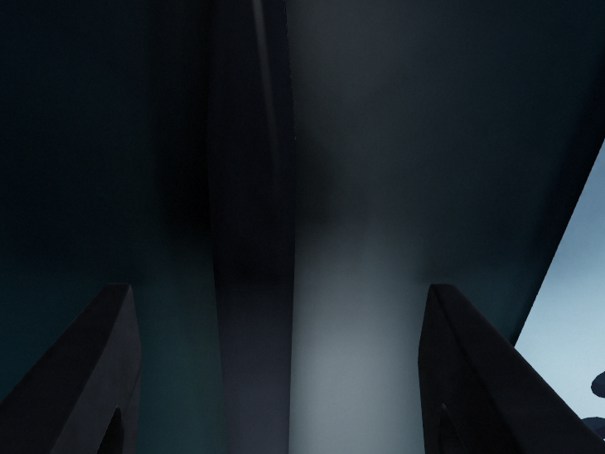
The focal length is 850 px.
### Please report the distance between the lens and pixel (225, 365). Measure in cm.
11.8

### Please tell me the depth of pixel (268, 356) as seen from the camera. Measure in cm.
11.6

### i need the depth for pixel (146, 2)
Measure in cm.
9.0

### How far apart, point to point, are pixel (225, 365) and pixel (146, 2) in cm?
5.2

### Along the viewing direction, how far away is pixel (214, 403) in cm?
13.2

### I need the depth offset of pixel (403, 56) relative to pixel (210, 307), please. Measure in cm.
-2.4

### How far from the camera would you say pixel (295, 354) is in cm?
12.5

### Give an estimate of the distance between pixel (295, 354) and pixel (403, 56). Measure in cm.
5.0

